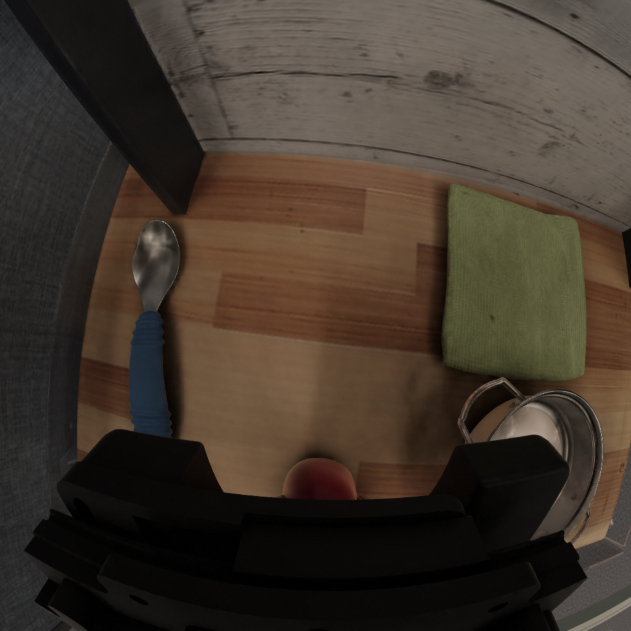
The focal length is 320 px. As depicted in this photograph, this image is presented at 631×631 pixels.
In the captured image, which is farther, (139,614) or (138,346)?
(138,346)

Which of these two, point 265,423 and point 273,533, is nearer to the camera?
point 273,533

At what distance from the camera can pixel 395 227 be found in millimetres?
171

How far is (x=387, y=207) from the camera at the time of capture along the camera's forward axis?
172 millimetres

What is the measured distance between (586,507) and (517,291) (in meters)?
0.140

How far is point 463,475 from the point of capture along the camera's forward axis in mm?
43

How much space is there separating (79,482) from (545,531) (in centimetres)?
22.0

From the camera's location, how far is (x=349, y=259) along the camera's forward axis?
168 millimetres

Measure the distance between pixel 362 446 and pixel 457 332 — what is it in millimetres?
76

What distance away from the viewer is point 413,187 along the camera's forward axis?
0.174 metres

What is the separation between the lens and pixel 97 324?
16.5cm

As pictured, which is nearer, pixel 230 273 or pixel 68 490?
pixel 68 490

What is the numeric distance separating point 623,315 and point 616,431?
0.284 ft

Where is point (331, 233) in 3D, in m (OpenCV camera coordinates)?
(0.009, -0.045, 0.170)

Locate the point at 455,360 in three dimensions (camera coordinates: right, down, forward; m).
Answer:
(0.071, 0.023, 0.151)

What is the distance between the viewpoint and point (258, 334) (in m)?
0.163

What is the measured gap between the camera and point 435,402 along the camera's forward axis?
0.156 metres
